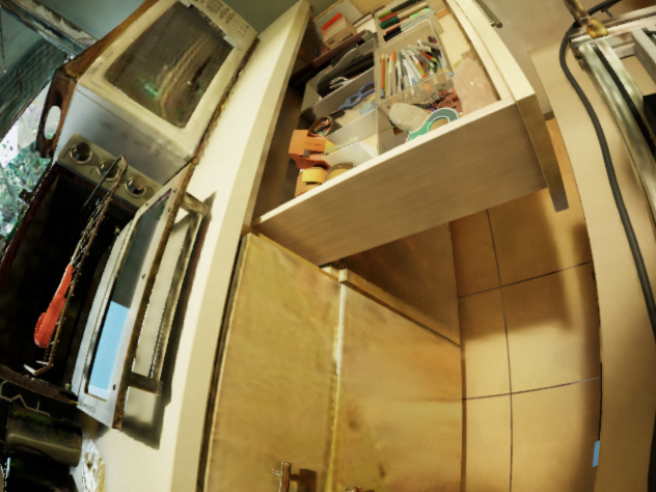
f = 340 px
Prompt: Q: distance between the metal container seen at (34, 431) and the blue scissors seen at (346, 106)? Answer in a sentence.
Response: The distance of the metal container seen at (34, 431) from the blue scissors seen at (346, 106) is about 99.6 centimetres.

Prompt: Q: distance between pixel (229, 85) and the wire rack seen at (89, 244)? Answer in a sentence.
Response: The distance of pixel (229, 85) from the wire rack seen at (89, 244) is about 57.0 centimetres.

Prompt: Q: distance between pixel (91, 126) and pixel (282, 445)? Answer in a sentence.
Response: The distance of pixel (91, 126) from pixel (282, 445) is about 67.5 centimetres.

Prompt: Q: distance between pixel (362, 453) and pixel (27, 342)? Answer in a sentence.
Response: The distance of pixel (362, 453) from pixel (27, 342) is about 70.9 centimetres.

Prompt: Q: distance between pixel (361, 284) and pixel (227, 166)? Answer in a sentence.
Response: The distance of pixel (361, 284) from pixel (227, 166) is about 31.7 centimetres.

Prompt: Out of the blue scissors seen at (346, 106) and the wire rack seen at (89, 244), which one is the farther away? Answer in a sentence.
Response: Between the blue scissors seen at (346, 106) and the wire rack seen at (89, 244), the greater distance from the camera belongs to the blue scissors.

